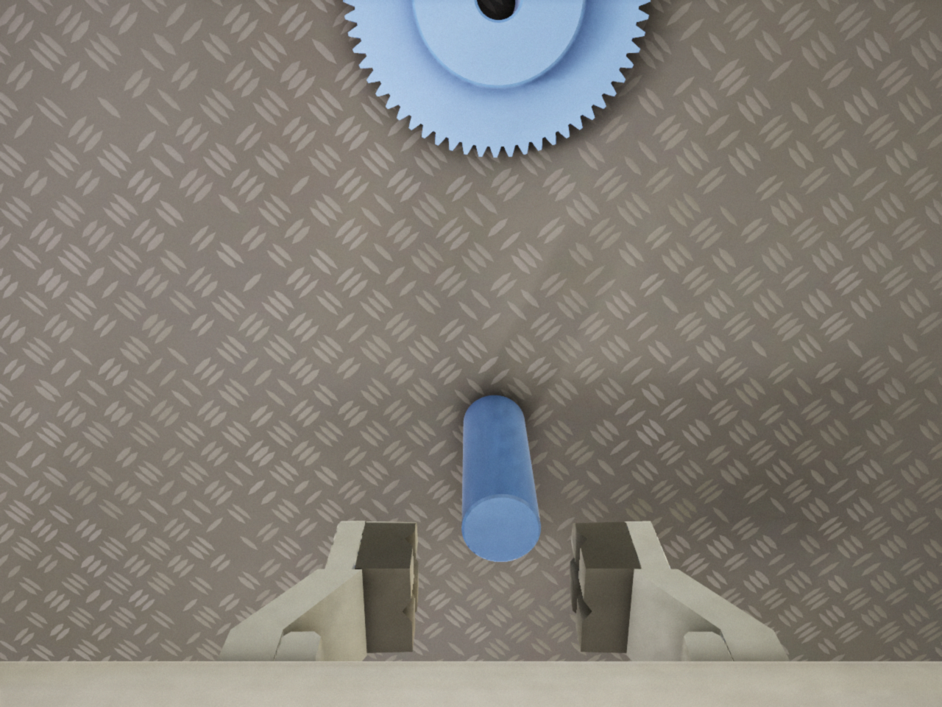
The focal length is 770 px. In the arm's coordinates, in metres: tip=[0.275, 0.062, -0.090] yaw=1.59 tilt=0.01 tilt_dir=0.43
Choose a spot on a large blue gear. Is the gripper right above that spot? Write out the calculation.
Large blue gear: pixel (575, 51)
Going straight down, the gripper lands at: (493, 534)
Error right in the image ≈ 0.018 m
Error up in the image ≈ 0.092 m
Image right, in the arm's axes = (cos(yaw), sin(yaw)) = (cos(1.59), sin(1.59)) = (-0.019, 1.000)
Image up, in the arm's axes = (-sin(yaw), cos(yaw)) = (-1.000, -0.019)
Move = error right × image right + error up × image up = 0.018 × (-0.019, 1.000) + 0.092 × (-1.000, -0.019) = (-0.092, 0.016) m
New position = tip + move = (0.275, 0.062) + (-0.092, 0.016) = (0.183, 0.078) m
Distance to move = √((-0.092)² + 0.016²) = 0.093 m
Lined up (within 0.02 m)? 0.093 ≥ 0.02, so no
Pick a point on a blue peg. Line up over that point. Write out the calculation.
Blue peg: pixel (495, 432)
Going straight down, the gripper lands at: (493, 534)
Error right in the image ≈ 0.001 m
Error up in the image ≈ 0.009 m
Image right, in the arm's axes = (cos(yaw), sin(yaw)) = (cos(1.59), sin(1.59)) = (-0.019, 1.000)
Image up, in the arm's axes = (-sin(yaw), cos(yaw)) = (-1.000, -0.019)
Move = error right × image right + error up × image up = 0.001 × (-0.019, 1.000) + 0.009 × (-1.000, -0.019) = (-0.009, 0.001) m
New position = tip + move = (0.275, 0.062) + (-0.009, 0.001) = (0.266, 0.063) m
Distance to move = √((-0.009)² + 0.001²) = 0.009 m
Lined up to begin with (within 0.02 m)? 0.009 < 0.02, so yes
